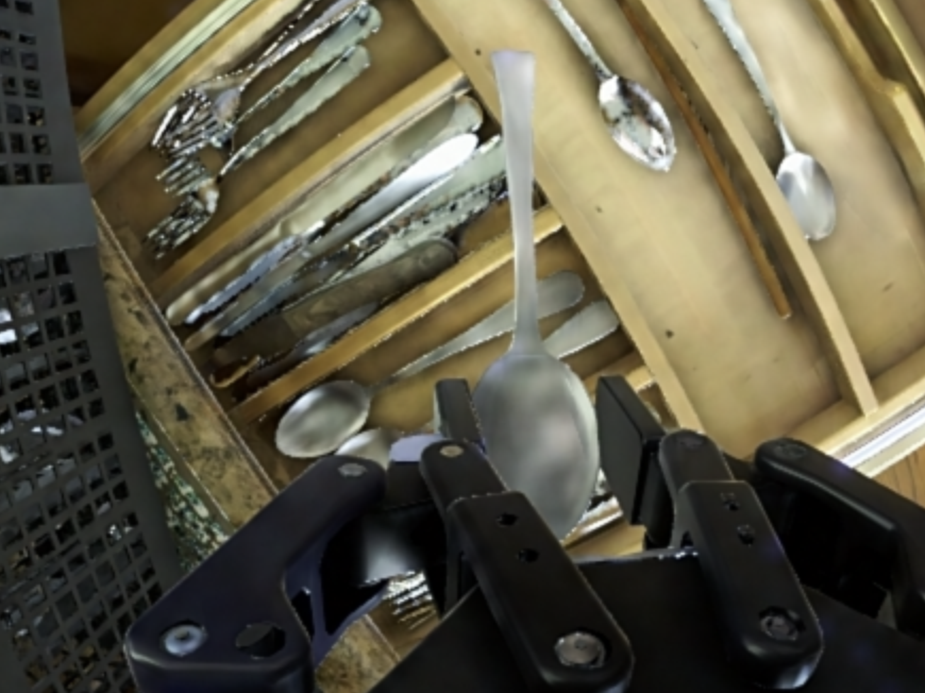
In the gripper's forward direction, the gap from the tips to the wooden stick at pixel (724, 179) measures 7 inches.
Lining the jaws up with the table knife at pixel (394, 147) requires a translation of 1 inch left and 2 inches up.
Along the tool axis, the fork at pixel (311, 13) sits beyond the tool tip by 10 inches.
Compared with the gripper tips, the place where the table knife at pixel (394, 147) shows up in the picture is higher.
